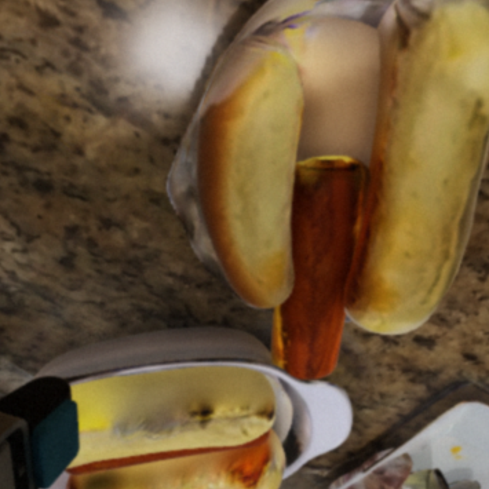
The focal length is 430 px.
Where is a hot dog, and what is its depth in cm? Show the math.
Location: (327, 86)
Edge pixels: (204, 92), (483, 168)
Size in the image = √((483 − 204)² + (168 − 92)²) = 289 px
True size ≈ 10.3 cm
Depth = focal length × true size ÷ size in the image = 430 × 10.3 ÷ 289 = 15.3 cm
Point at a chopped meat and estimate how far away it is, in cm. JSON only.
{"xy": [385, 485], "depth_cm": 34.4}
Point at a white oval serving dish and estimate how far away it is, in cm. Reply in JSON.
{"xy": [325, 424], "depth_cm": 26.2}
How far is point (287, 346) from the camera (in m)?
0.23
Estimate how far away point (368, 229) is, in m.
0.19
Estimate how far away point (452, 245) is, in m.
0.16
